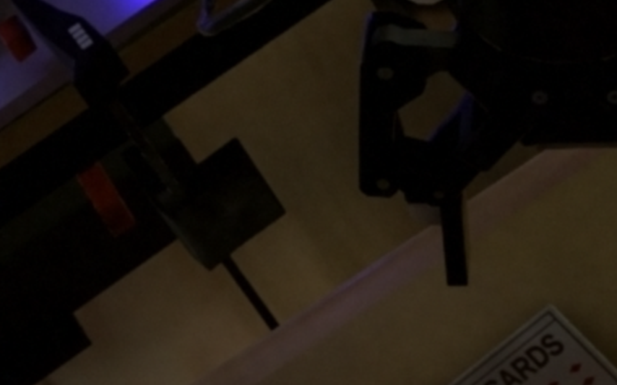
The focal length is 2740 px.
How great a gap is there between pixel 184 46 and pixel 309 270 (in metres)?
0.936

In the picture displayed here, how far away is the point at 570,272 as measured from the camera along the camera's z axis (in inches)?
43.31

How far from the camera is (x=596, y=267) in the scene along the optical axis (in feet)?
3.596

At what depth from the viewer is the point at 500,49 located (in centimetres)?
86.9

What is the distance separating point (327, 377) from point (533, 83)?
25.9 cm

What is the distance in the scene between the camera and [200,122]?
238.3cm

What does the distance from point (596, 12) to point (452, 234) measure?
0.126 meters

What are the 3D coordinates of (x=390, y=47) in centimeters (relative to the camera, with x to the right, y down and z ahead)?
(2.7, -4.7, 90.0)

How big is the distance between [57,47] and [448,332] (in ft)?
0.755

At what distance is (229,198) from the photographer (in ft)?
4.143

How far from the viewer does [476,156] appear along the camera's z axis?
91.3 cm

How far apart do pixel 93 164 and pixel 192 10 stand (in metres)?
0.102

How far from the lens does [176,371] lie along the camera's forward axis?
7.282ft

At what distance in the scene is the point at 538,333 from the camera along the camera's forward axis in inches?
41.86

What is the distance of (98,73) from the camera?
119.0 cm

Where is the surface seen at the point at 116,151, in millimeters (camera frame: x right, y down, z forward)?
(-150, -32, 2131)

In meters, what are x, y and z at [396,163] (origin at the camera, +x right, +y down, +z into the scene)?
(0.030, -0.010, 0.928)
